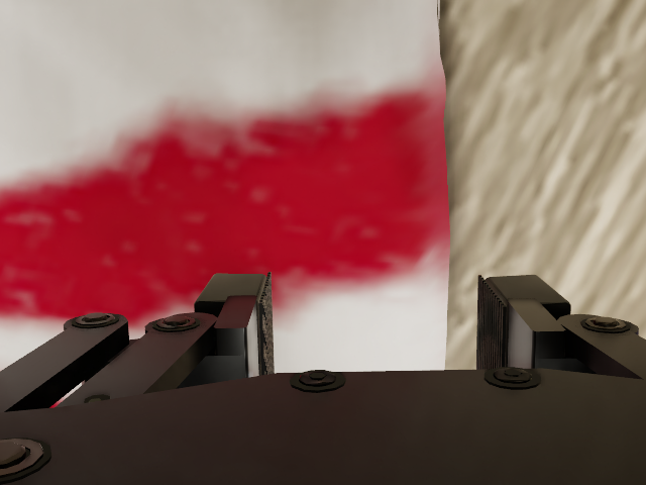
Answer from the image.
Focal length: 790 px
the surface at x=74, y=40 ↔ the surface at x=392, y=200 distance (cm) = 6.6
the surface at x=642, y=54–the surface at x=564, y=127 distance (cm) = 2.0
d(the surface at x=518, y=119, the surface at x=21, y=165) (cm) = 9.6
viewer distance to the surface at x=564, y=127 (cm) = 15.8
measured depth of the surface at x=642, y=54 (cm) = 15.4
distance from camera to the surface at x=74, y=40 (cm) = 14.4
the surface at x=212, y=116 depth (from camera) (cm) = 14.8
